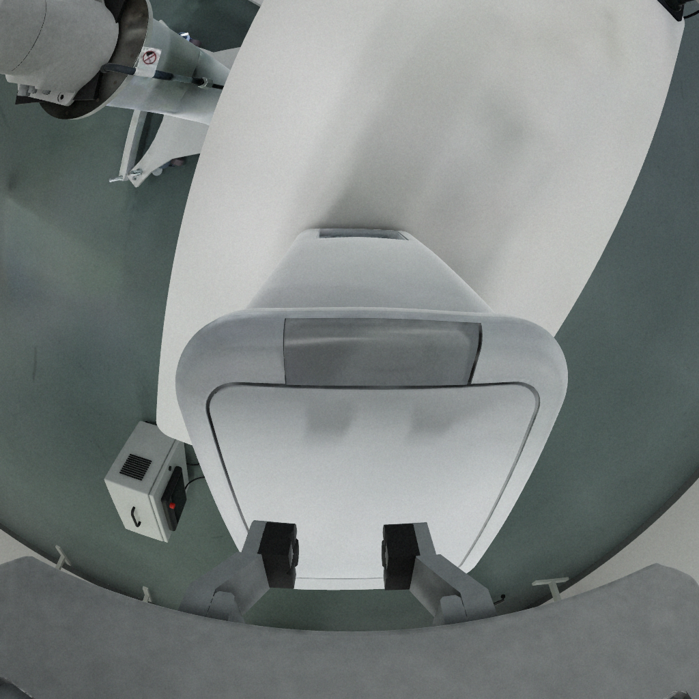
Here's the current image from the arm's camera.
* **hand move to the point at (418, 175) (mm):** right 91, up 205, forward 347
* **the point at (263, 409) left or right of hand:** left
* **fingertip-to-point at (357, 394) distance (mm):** 55
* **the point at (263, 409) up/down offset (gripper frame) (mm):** up 29
